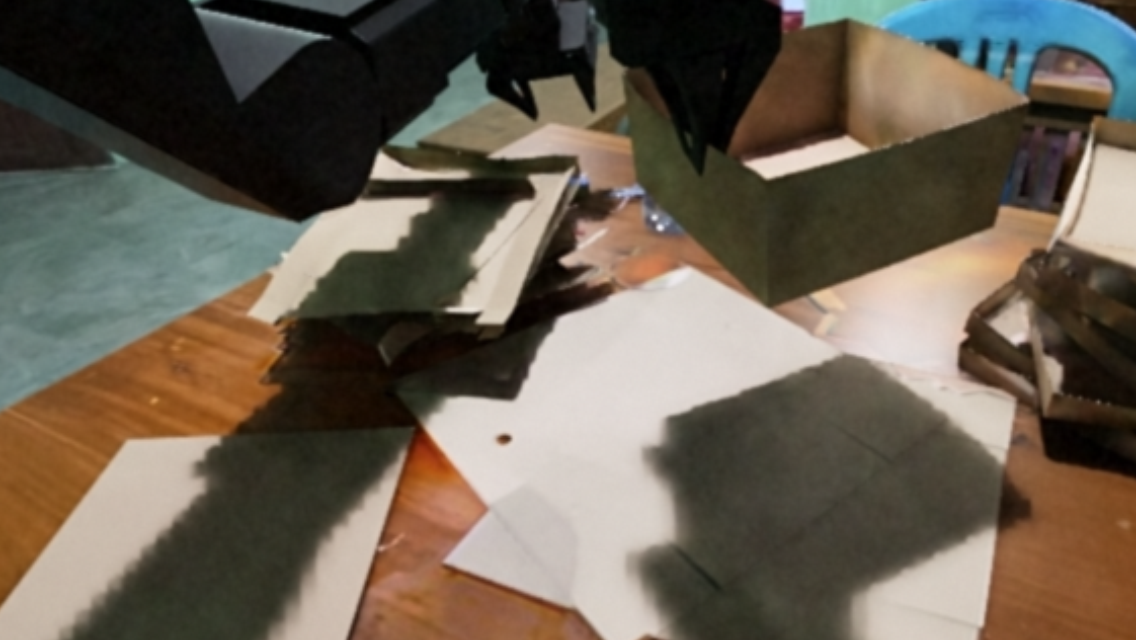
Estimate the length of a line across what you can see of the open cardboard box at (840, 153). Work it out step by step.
Physical size ~ 19.5 cm
Edge pixels: (654, 199), (1028, 108)
Size in the image = sqrt((1028 - 654)**2 + (199 - 108)**2) = 385 px
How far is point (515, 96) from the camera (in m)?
0.784
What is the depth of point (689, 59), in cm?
32.8
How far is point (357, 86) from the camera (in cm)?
45.8
